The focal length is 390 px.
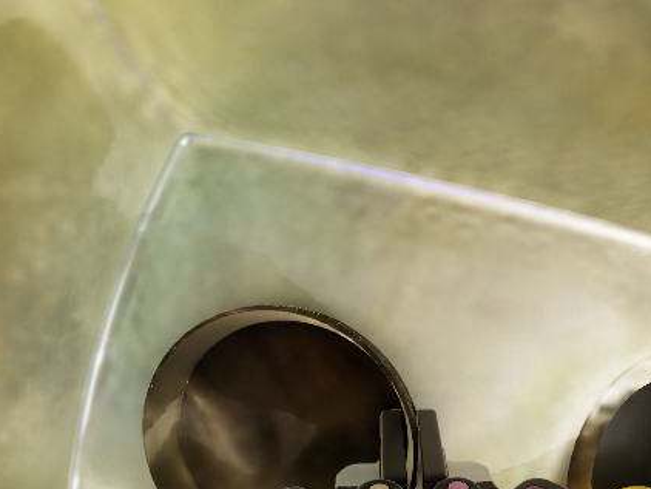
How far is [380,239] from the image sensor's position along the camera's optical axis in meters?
0.162

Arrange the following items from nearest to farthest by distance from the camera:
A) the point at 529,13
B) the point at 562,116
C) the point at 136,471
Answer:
the point at 529,13 → the point at 562,116 → the point at 136,471

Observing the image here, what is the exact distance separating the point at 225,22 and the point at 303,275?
0.103 metres

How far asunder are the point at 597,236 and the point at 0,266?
0.796 feet

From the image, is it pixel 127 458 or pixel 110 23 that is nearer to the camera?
pixel 110 23

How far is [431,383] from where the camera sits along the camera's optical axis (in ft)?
0.465

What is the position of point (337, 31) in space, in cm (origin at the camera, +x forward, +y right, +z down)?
(9.7, 0.2, -5.9)

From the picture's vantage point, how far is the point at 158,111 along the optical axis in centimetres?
16.6

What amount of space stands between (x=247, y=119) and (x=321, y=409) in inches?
4.80

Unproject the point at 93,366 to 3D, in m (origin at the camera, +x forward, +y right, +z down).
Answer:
(0.160, -0.114, 0.059)

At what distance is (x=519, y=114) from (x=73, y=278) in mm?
180

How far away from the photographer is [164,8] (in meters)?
0.104

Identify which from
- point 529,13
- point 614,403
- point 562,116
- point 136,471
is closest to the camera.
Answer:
point 529,13

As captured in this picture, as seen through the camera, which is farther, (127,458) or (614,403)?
(127,458)

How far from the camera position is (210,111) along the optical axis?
16.3 cm

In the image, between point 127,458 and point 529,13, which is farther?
point 127,458

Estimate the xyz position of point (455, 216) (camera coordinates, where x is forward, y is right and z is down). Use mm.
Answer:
(159, 56, -12)

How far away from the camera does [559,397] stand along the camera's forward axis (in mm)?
130

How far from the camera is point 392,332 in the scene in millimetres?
150

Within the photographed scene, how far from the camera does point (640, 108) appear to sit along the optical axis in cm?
7.8

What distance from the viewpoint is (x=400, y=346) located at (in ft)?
0.486

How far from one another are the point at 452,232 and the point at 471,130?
2.02 inches

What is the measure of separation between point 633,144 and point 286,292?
14.3 cm
